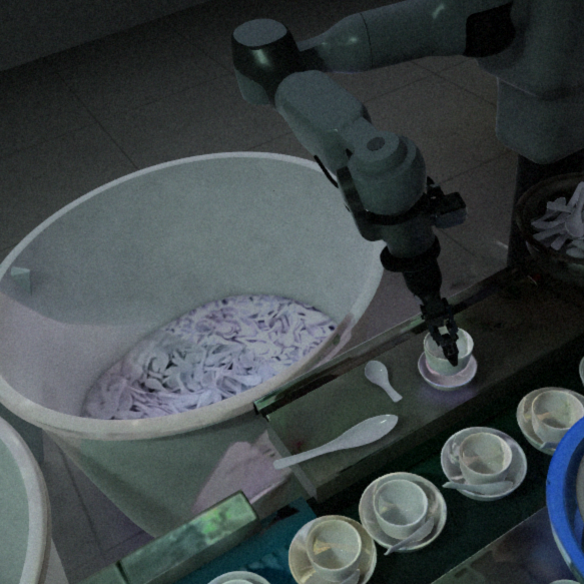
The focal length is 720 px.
Q: What depth does the camera see the cup at (x=397, y=522) at in m? Roughly is fine.
A: About 1.0 m
Q: What's the camera's distance to the spot at pixel (x=570, y=49) in m? Roughly is fine.
A: About 1.2 m
Q: How far do you reckon the spot at pixel (x=532, y=248) is from the cup at (x=397, y=522) in m? Roughly is fine.
A: About 0.5 m
Q: How far back from the lens is the spot at pixel (x=84, y=309) in m? Roughly is fine.
A: About 2.0 m
Q: What distance is there between the spot at pixel (x=40, y=403) and the spot at pixel (x=88, y=320) in m? Roughly is fine.
A: About 0.3 m
